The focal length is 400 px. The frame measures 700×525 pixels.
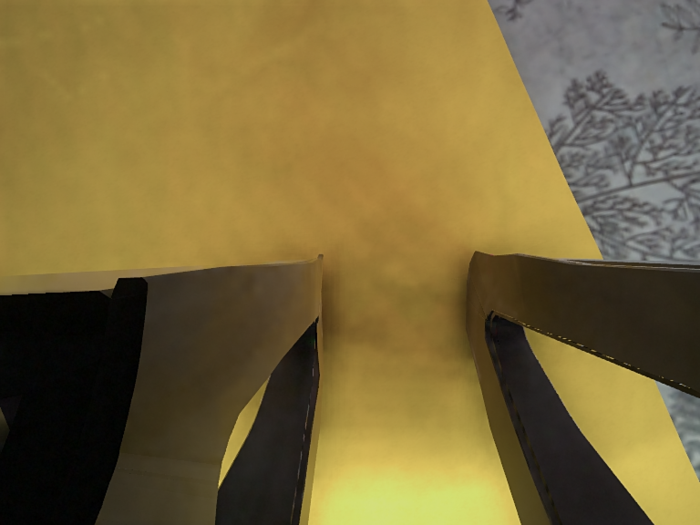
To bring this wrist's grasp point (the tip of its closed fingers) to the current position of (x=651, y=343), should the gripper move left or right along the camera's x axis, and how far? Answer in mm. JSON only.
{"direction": "right", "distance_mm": 16}

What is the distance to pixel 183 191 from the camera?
0.088m

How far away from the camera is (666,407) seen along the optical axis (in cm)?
8.6

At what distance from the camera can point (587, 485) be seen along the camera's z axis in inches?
2.12

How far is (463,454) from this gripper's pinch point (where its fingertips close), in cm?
3.7

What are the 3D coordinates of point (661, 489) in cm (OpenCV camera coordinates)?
(6.3, 4.6, 8.2)

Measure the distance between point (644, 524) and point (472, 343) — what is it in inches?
1.43

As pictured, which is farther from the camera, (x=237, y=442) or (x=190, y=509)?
(x=237, y=442)

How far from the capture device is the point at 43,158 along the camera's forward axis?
0.090 meters

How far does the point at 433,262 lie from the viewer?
0.281ft

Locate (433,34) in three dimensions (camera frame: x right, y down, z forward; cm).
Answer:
(1.8, -4.9, 8.7)

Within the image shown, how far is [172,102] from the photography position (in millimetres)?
88

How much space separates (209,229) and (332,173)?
2.9 cm

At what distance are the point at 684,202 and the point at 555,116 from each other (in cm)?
3.3

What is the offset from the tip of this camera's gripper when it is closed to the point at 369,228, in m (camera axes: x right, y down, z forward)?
(-0.005, -0.014, 0.004)

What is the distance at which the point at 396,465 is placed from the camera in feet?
0.281

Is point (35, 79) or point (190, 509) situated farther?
point (35, 79)

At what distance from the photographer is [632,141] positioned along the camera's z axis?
0.286 feet

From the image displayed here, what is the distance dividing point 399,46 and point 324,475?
0.093 metres

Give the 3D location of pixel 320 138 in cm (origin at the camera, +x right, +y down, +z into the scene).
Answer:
(-0.6, -2.7, 8.8)

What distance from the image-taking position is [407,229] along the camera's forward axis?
8.6cm

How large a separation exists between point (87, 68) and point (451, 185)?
84 millimetres

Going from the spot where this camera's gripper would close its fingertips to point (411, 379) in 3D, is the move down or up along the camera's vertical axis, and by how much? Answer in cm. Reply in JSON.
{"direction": "down", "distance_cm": 1.8}

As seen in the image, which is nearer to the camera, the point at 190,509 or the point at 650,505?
the point at 190,509

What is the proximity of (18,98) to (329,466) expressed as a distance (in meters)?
0.106
